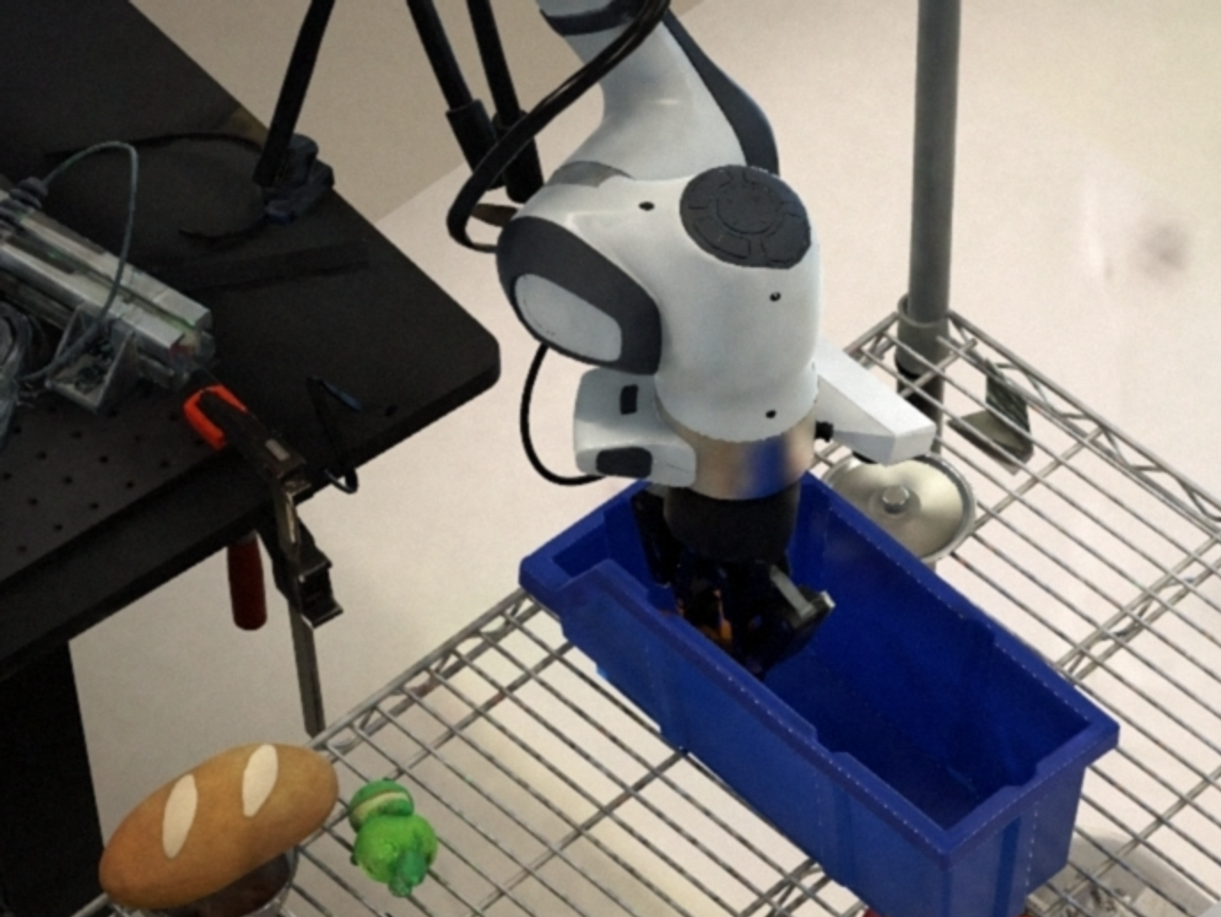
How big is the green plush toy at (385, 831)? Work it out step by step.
Physical size ≈ 5.9 cm
Endpoints: (348, 805), (431, 864)
Apparent size = √((431 − 348)² + (864 − 805)²) = 102 px
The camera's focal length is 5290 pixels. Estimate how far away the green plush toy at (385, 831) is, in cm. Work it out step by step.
Distance = focal length × physical size ÷ apparent size = 5290 × 5.9 ÷ 102 = 306.0 cm
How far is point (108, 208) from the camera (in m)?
3.256
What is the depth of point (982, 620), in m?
2.929
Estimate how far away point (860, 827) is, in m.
2.907
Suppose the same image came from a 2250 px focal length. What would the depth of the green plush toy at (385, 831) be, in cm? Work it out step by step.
Distance = focal length × physical size ÷ apparent size = 2250 × 5.9 ÷ 102 = 130.1 cm
